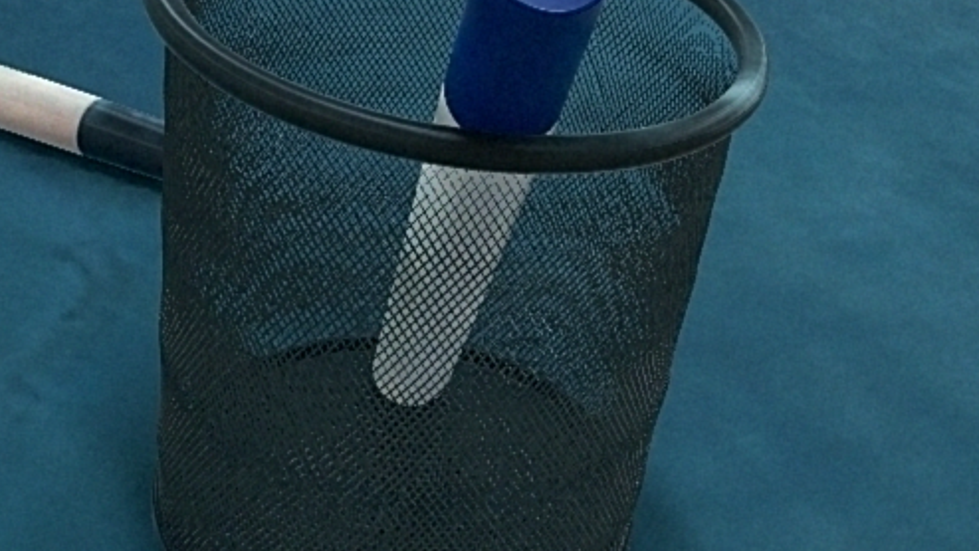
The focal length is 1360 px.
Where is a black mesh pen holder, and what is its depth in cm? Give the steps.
Pixel: (407, 534)
Opposite edges: (162, 286), (693, 286)
Size in pixels = 693 − 162 = 531 px
Real size ≈ 7.6 cm
Distance = focal length × real size / size in pixels = 1360 × 7.6 / 531 = 19.5 cm
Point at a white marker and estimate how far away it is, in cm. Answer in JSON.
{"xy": [44, 111], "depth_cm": 31.3}
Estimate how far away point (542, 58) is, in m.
0.149
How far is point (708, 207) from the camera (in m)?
0.201
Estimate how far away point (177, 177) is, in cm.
18.8
